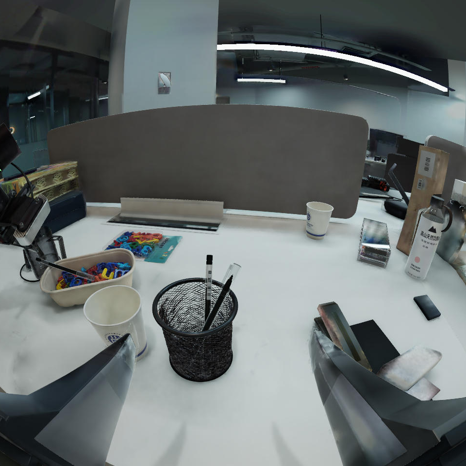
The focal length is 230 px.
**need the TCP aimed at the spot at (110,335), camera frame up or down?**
Down

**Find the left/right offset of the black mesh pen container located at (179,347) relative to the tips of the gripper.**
1.9 inches to the left

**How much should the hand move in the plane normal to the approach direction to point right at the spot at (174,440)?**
2.2 inches to the left, then 6.9 inches down

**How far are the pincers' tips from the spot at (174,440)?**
7.3 inches

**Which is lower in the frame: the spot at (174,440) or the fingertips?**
The spot at (174,440)

